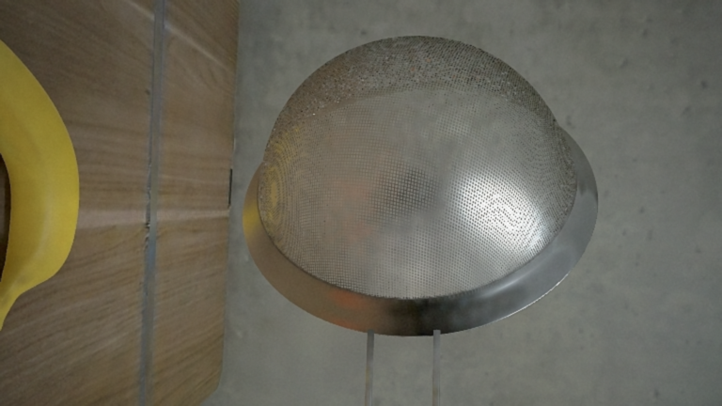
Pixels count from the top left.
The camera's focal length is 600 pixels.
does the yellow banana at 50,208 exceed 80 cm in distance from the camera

no

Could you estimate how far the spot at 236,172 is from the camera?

Around 75.7 cm.

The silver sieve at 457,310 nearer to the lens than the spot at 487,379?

yes

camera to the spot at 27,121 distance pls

The spot at 27,121 sits about 30.9 cm away.

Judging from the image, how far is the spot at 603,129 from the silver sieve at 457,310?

Best guess: 61.0 cm.

